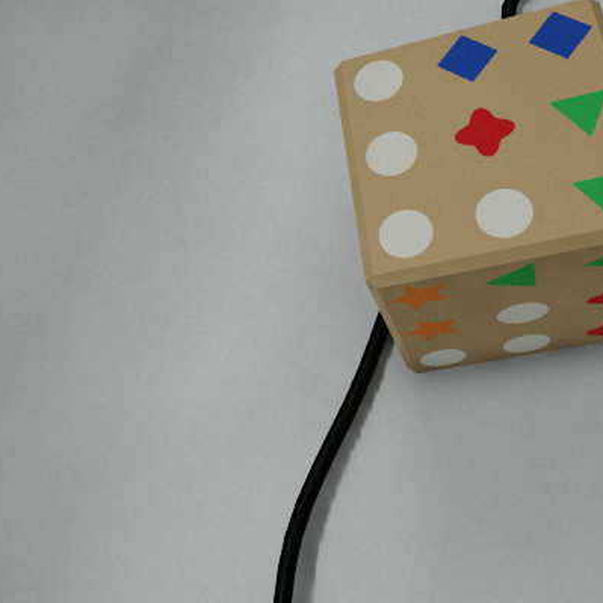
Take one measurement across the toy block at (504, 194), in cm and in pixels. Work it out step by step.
Physical size ≈ 7.7 cm
Edge pixels: (461, 30), (545, 351)
Apparent size = √((545 - 461)² + (351 - 30)²) = 332 px
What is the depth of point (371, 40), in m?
0.285
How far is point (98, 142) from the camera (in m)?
0.302
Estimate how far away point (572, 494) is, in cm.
21.1
